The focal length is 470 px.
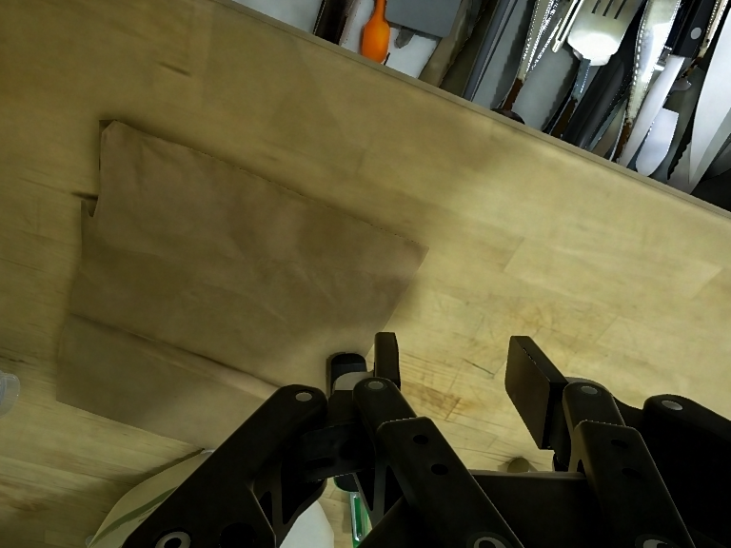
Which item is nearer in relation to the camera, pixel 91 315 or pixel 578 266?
pixel 578 266

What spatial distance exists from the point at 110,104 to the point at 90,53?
0.021 metres

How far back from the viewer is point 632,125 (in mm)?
381

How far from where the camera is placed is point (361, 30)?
359 millimetres

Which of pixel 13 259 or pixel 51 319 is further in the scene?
pixel 51 319

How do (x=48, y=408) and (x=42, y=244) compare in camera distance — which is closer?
(x=42, y=244)

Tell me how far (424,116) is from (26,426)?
1.116 ft

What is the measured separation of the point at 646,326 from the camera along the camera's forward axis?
0.265m

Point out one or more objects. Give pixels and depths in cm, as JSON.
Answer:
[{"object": "brown paper", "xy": [165, 253], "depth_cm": 24.4}, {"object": "long metal utensil", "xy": [545, 6], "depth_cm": 33.0}, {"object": "fork", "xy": [589, 28], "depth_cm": 34.1}, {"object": "metal cutlery", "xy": [655, 33], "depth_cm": 33.1}, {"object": "butter knife", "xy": [661, 133], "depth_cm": 37.8}]

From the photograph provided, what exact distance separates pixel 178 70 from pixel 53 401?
0.244 m

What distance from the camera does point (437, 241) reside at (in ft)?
0.786

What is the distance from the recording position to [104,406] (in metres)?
0.311

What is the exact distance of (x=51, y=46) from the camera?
0.195 m

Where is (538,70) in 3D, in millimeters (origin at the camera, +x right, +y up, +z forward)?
(135, 159, 364)

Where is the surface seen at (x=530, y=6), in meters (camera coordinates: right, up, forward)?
(0.121, 0.196, 0.341)

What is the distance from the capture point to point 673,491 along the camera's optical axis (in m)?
0.117

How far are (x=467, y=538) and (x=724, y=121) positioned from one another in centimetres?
42.9

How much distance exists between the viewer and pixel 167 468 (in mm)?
349
